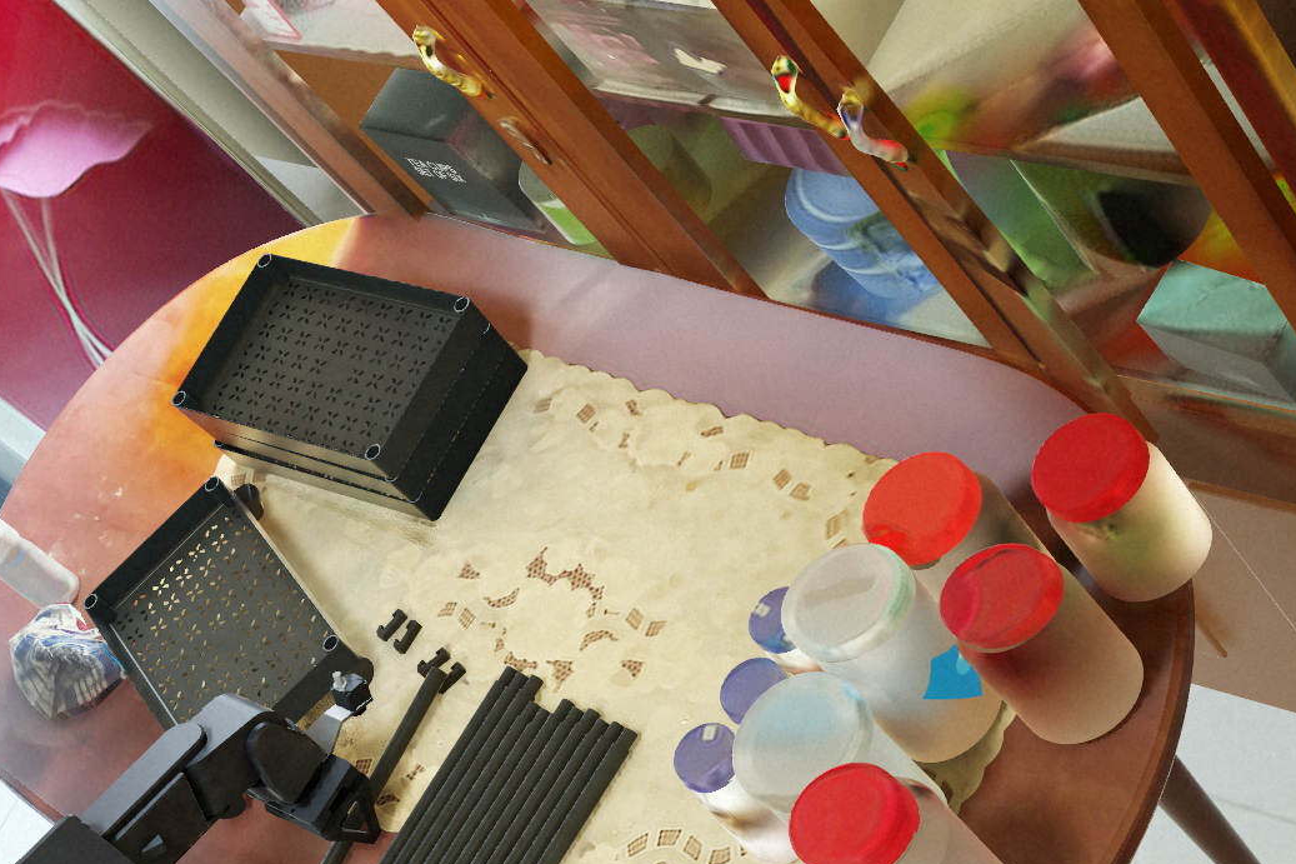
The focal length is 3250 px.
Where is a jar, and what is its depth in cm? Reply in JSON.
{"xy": [1104, 674], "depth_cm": 254.6}
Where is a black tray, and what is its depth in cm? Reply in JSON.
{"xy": [106, 614], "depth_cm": 325.6}
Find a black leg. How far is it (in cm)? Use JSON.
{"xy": [429, 684], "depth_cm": 299.1}
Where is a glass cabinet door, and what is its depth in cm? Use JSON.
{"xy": [1150, 35], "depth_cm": 220.8}
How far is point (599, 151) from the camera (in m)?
2.96
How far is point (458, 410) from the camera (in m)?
3.12
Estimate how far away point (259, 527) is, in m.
3.20
